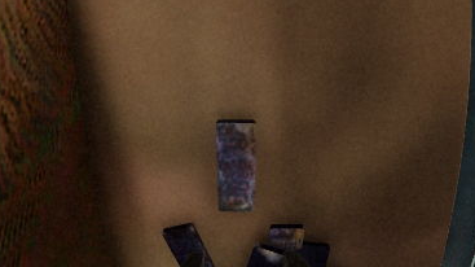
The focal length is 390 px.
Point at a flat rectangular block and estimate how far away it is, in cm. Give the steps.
Location: (236, 174)
Edges: (217, 165), (255, 165)
Span in pixels = 255 − 217 = 38 px
Real span ≈ 1.0 cm
Depth = focal length × real span / span in pixels = 390 × 1.0 / 38 = 10.3 cm
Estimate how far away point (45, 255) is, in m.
0.07
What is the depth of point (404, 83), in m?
0.09
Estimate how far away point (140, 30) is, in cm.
9.1
